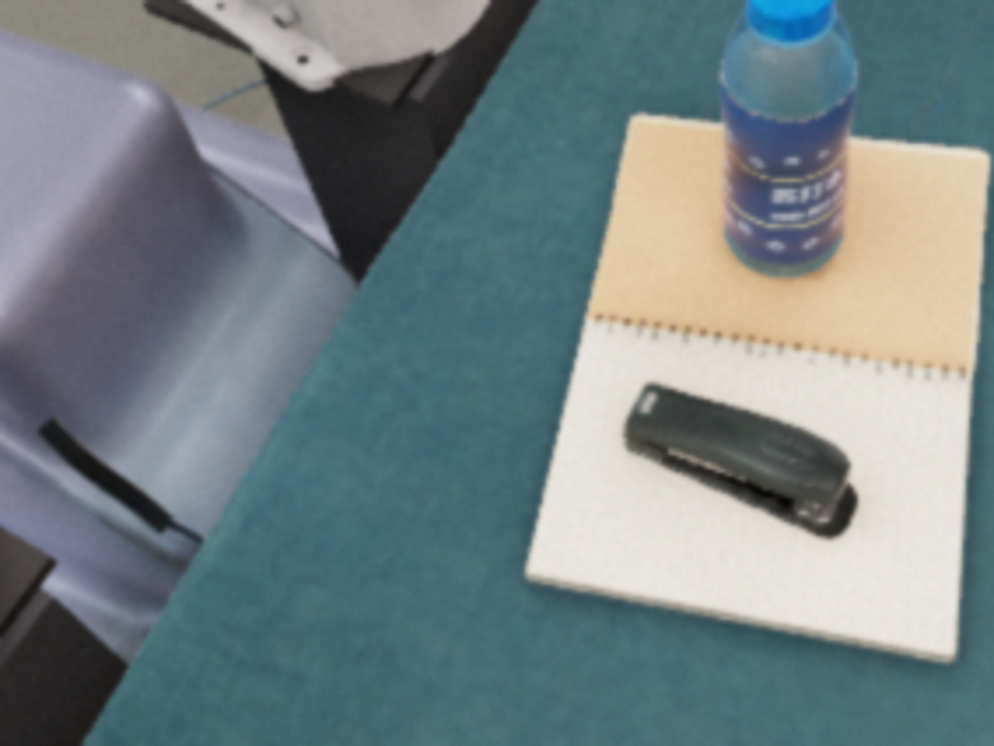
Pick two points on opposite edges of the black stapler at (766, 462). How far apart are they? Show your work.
Actual size ≈ 12.2 cm
Edge pixels: (634, 402), (856, 503)
Size in the image = √((856 - 634)² + (503 - 402)²) = 244 px
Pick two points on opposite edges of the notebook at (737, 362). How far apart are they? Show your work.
Actual size ≈ 20.8 cm
Edge pixels: (583, 332), (969, 408)
Size in the image = √((969 - 583)² + (408 - 332)²) = 393 px
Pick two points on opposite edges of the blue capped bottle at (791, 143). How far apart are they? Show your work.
Actual size ≈ 6.2 cm
Edge pixels: (725, 143), (850, 143)
Size in the image = 850 - 725 = 125 px
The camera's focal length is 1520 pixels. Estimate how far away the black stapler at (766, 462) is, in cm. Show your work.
Distance = focal length × actual size / size in the image = 1520 × 12.2 / 244 = 76.0 cm
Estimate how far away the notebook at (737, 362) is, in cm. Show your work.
Distance = focal length × actual size / size in the image = 1520 × 20.8 / 393 = 80.4 cm
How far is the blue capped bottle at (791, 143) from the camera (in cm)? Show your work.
Distance = focal length × actual size / size in the image = 1520 × 6.2 / 125 = 75.4 cm
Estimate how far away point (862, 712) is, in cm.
71.9
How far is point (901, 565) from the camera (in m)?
0.75
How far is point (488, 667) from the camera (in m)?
0.75
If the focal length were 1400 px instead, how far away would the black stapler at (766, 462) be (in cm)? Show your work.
Distance = focal length × actual size / size in the image = 1400 × 12.2 / 244 = 70.0 cm
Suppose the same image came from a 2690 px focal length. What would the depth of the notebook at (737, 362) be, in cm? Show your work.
Distance = focal length × actual size / size in the image = 2690 × 20.8 / 393 = 142.4 cm
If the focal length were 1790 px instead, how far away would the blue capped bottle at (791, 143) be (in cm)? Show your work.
Distance = focal length × actual size / size in the image = 1790 × 6.2 / 125 = 88.8 cm
